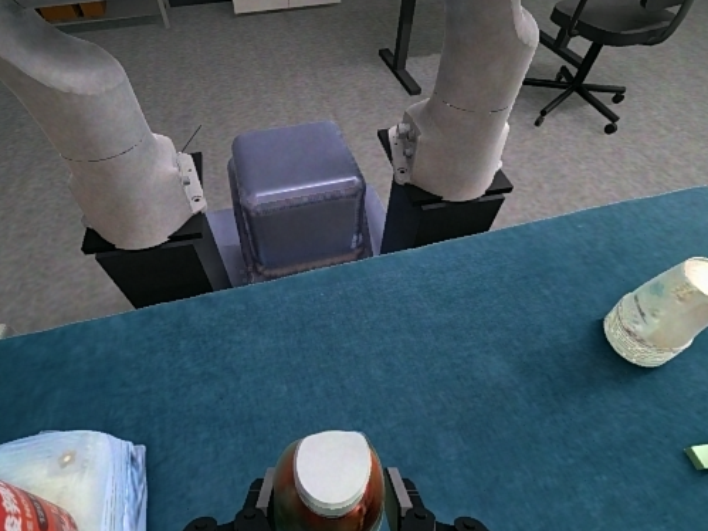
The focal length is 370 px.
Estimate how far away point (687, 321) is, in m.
0.362
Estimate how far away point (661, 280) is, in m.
0.375
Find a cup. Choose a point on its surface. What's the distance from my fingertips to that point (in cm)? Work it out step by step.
Where the fingertips would meet: at (332, 488), depth ≈ 19.4 cm
Cup: at (707, 297), depth ≈ 33.9 cm
Forward = object depth - fingertip depth = 33.9 - 19.4 = 14.5 cm
Right of the fingertips ≈ 34.9 cm
Down from the fingertips ≈ -9.2 cm
Total distance = √(forward² + right² + down²) = √(14.5² + 34.9² + (-9.2)²) = 38.9 cm
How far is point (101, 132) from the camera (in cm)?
41.3
